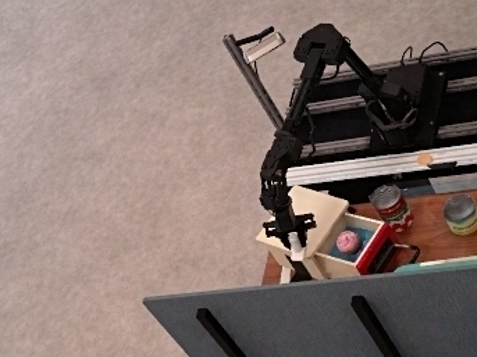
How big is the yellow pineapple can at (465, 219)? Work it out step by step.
True span ≈ 8.4 cm
Endpoints: (453, 195), (472, 234)
Span in the image = √((472 − 453)² + (234 − 195)²) = 43 px
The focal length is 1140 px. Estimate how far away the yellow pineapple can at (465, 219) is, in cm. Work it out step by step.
Depth = focal length × true span / span in the image = 1140 × 8.4 / 43 = 222.7 cm
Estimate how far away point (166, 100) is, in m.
4.051
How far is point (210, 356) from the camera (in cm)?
226.9
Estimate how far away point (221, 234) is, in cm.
352.2
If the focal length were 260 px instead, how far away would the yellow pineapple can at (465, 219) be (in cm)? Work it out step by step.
Depth = focal length × true span / span in the image = 260 × 8.4 / 43 = 50.8 cm
